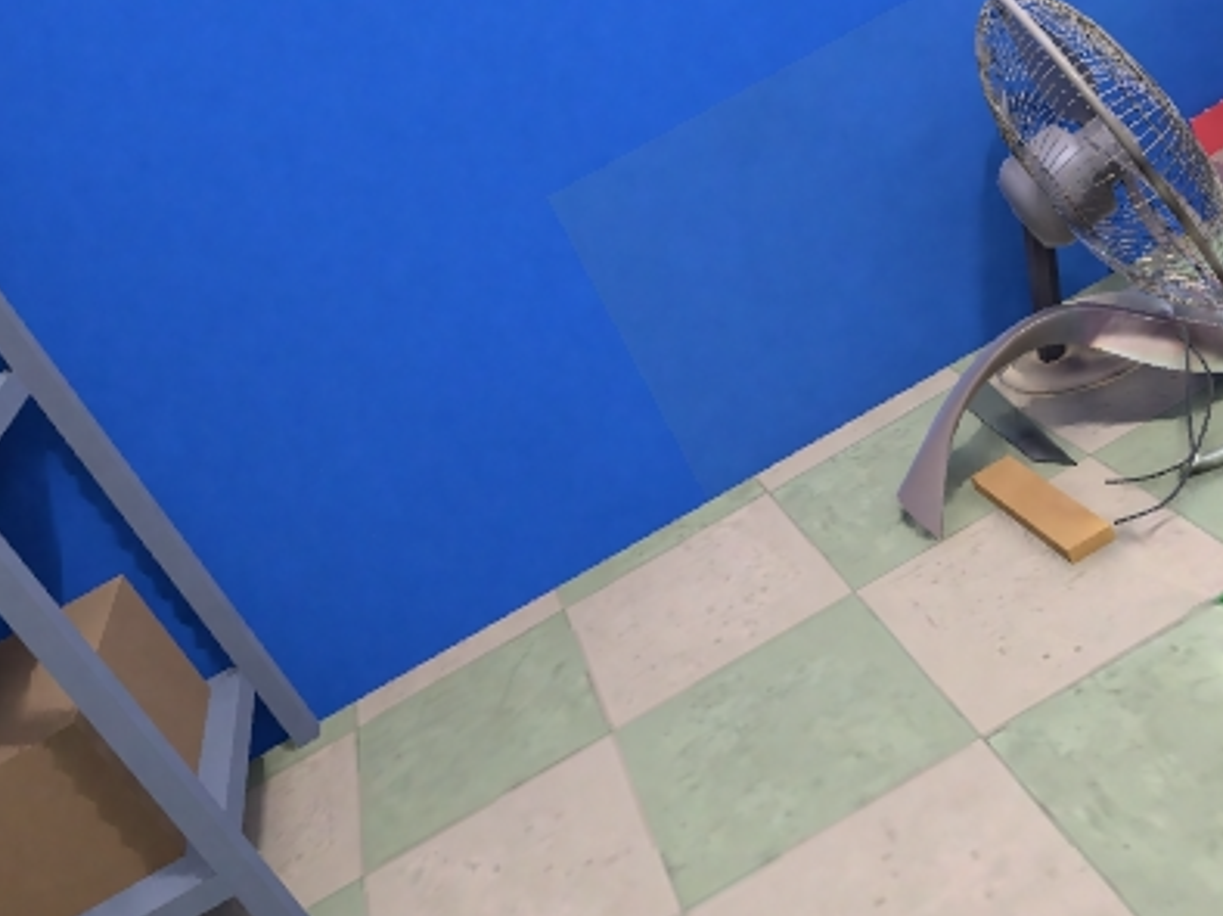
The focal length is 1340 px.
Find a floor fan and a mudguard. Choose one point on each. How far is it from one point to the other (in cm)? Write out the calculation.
Floor fan: pixel (1053, 184), depth ≈ 143.3 cm
Mudguard: pixel (920, 498), depth ≈ 145.1 cm
Offset across the image ≈ 36.5 cm
Depth offset = 145.1 − 143.3 = 1.8 cm
Total distance = √(offset across the image² + depth offset²) = √(36.5² + 1.8²) = 36.5 cm
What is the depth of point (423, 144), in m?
1.506
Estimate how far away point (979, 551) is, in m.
1.384
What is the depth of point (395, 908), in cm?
131.5
